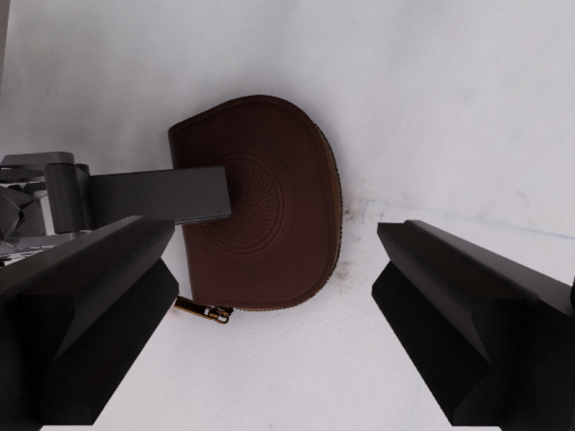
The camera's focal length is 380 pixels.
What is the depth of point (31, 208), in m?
0.177
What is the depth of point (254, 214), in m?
0.192
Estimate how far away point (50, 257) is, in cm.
6.5
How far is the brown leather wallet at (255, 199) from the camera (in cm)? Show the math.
Actual size ≈ 11.0 cm
Opposite edges: (252, 94), (260, 311)
Apparent size = √((260 - 252)² + (311 - 94)²) = 217 px
Depth = focal length × actual size / apparent size = 380 × 11.0 / 217 = 19.3 cm
